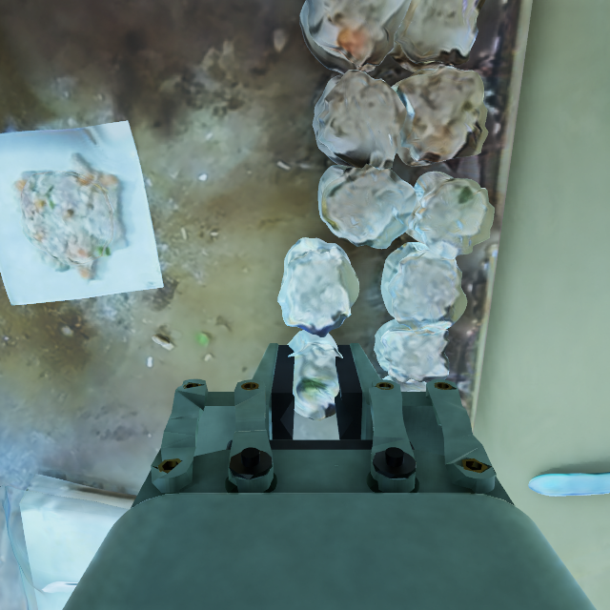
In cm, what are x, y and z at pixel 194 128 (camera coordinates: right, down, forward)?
(-4.7, -7.5, 19.7)

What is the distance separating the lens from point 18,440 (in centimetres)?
24.6

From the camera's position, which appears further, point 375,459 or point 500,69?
point 500,69

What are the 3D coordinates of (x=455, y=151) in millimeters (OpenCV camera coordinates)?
(60, -61, 184)

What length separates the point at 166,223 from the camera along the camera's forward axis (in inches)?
8.25

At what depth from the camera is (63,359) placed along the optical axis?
9.10 inches

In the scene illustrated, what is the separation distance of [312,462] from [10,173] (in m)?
0.18

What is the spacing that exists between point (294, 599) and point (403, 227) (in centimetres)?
15.1

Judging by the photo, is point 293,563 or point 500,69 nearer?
point 293,563

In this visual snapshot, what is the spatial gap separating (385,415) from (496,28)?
0.16 m

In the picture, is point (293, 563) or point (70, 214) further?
point (70, 214)

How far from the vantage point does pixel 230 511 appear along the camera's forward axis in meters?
0.09

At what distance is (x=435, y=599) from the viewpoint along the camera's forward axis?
72mm

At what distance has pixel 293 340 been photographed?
210 millimetres

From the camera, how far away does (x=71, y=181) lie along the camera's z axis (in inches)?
7.84

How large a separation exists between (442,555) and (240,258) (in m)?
0.16

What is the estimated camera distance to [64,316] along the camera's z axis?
22.4cm
